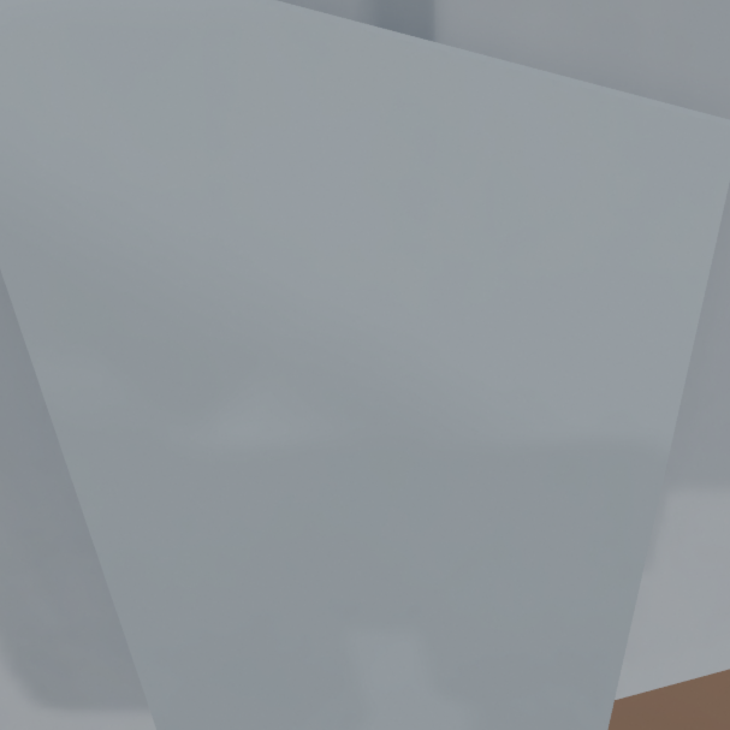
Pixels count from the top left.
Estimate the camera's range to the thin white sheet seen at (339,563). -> Depth: 9.1 centimetres.
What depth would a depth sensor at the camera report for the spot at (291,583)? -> Around 9.3 centimetres.
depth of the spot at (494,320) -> Somewhere near 7.3 centimetres.
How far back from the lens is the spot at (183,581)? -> That's 9.3 centimetres.
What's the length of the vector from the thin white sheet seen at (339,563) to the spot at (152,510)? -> I'd say 1.7 centimetres.
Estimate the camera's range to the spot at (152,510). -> It's 8.7 centimetres away.
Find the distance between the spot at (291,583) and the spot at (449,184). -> ~4.3 centimetres
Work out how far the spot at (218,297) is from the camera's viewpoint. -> Depth: 7.3 centimetres.
